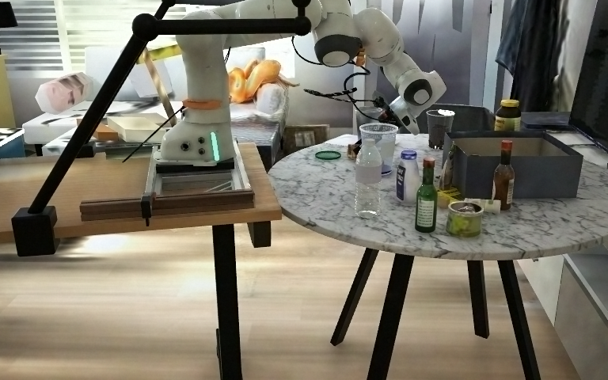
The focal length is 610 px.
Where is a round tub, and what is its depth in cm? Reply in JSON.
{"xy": [466, 221], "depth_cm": 139.6}
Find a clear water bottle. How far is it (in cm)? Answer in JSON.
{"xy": [364, 203], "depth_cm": 151.6}
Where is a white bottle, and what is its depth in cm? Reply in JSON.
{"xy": [407, 171], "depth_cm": 158.5}
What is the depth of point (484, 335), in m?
2.335
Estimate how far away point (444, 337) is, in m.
2.352
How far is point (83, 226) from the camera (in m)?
1.382
